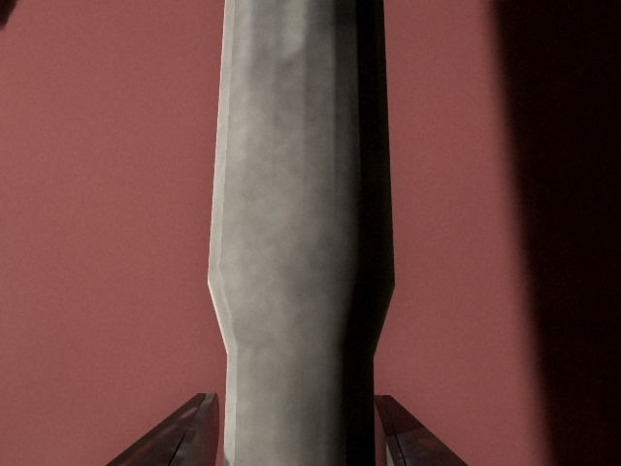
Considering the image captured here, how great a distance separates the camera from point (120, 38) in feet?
0.523

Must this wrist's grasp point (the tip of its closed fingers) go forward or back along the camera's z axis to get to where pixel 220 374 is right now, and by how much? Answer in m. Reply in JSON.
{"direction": "forward", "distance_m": 0.032}

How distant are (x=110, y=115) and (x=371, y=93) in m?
0.080

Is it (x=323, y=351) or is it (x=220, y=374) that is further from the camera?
(x=220, y=374)

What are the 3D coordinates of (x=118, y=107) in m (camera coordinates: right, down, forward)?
(-0.041, -0.027, 0.153)

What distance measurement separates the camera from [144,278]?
0.140m

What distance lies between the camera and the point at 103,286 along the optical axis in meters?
0.139

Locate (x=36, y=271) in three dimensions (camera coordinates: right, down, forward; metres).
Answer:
(-0.054, 0.008, 0.140)

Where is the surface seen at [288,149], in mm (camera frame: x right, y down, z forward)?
(-3, -10, 84)

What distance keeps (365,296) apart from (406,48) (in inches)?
3.60

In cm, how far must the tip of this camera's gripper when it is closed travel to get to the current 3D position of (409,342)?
4.0

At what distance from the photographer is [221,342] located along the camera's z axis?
0.443 ft

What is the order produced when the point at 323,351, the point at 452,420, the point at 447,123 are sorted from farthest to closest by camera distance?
the point at 447,123
the point at 452,420
the point at 323,351

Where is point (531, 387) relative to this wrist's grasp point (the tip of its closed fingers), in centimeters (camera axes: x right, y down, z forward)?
(4.3, 0.4, 3.1)

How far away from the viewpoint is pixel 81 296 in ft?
0.454

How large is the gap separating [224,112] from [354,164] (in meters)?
0.020

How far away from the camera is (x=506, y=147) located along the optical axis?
0.149 metres

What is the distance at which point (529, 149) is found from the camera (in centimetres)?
14.9

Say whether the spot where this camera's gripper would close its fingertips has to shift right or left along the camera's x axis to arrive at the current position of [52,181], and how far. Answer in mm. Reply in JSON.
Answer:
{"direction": "left", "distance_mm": 51}

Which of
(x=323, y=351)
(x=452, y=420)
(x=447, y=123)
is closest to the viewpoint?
(x=323, y=351)

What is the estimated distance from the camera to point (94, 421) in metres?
0.130

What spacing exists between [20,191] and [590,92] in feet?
0.400

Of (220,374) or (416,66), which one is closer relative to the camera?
(220,374)

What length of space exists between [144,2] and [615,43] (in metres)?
0.106

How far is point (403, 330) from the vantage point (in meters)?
0.136

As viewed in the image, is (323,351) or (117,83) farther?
(117,83)
